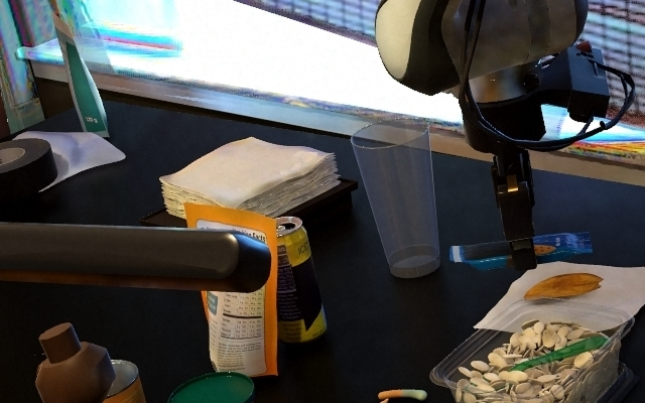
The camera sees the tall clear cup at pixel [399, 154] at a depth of 173 centimeters.
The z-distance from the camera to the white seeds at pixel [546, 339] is 150 centimeters.
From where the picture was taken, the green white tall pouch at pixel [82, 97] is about 253 centimeters away.
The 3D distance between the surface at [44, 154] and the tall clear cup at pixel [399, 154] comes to 82 centimeters.
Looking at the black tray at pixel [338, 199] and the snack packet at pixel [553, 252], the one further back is the black tray.
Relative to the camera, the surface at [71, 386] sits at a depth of 76 centimeters.
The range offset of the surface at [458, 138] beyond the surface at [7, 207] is 67 centimeters.
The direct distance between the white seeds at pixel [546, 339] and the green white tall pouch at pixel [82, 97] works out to 125 centimeters.
